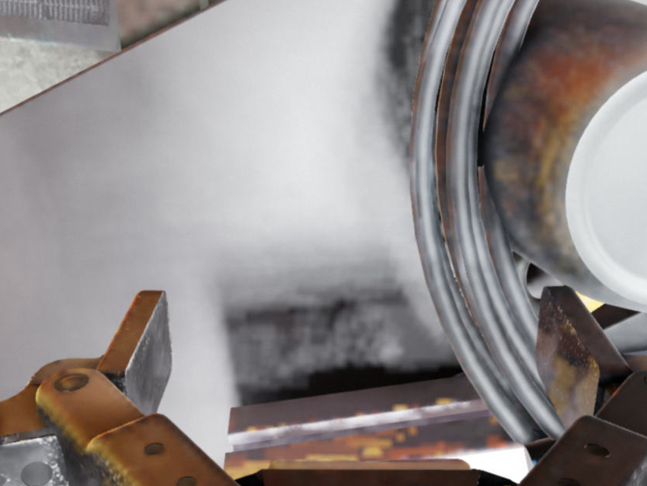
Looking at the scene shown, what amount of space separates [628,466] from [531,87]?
95mm

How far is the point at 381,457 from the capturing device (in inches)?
7.46

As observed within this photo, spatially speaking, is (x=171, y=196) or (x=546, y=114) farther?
(x=171, y=196)

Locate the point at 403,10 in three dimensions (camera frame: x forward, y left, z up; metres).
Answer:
(0.204, -0.023, 0.067)

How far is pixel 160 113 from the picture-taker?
20.9 cm

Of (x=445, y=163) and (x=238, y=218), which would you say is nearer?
(x=445, y=163)

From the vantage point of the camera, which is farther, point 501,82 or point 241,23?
point 241,23

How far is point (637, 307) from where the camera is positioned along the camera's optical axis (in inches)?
6.40

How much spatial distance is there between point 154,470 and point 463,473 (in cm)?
4.3

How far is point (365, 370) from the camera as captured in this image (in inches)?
9.44

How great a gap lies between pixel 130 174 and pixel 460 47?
103 millimetres

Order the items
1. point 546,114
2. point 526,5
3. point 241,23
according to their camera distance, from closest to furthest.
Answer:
1. point 546,114
2. point 526,5
3. point 241,23

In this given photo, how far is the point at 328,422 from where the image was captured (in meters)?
0.21

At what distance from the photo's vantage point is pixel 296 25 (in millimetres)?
203

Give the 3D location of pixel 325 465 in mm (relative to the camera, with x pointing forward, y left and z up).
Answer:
(106, 0, -33)

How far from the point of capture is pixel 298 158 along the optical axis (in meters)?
0.22

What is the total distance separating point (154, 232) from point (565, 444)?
0.496ft

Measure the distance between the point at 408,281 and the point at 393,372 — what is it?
33 mm

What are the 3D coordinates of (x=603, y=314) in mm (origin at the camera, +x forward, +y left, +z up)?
(232, -91, -23)

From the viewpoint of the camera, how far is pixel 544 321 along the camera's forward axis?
163 millimetres

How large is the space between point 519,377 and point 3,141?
0.16m

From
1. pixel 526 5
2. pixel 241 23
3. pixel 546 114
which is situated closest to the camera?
pixel 546 114

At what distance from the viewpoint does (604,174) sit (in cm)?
15.2
